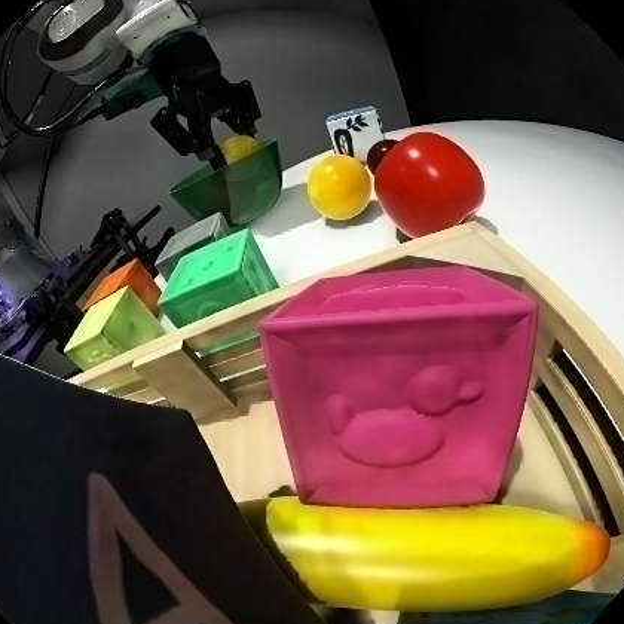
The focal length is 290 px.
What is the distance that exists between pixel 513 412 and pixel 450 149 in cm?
16.2

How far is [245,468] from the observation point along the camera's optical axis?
10.9cm

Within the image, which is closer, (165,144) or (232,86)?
(232,86)

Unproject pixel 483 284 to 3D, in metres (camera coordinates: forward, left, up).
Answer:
(0.064, -0.043, 0.007)

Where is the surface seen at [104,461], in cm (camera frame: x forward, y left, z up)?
(3.0, 3.1, -2.2)

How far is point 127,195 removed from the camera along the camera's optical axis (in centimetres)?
119.8

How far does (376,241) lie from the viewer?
0.715ft

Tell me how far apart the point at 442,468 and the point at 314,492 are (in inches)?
1.33

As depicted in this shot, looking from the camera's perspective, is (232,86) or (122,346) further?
(232,86)

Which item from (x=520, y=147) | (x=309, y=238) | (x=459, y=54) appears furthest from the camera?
(x=459, y=54)

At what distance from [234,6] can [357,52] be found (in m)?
0.629

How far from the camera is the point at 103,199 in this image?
46.00 inches

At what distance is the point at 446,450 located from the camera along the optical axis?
0.183 feet

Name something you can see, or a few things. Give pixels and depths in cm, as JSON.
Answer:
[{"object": "pink cube", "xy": [358, 346], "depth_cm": 5.4}, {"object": "green bowl", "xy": [247, 189], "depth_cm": 29.0}, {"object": "red fruit", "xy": [418, 196], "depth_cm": 15.5}, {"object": "yellow fruit", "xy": [348, 177], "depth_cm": 22.3}, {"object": "yellow banana", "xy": [433, 563], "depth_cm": 4.2}]

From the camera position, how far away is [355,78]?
1.068 meters

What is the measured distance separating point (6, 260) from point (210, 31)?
1298mm

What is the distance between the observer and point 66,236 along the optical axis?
3.968ft

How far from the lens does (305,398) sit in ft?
0.195
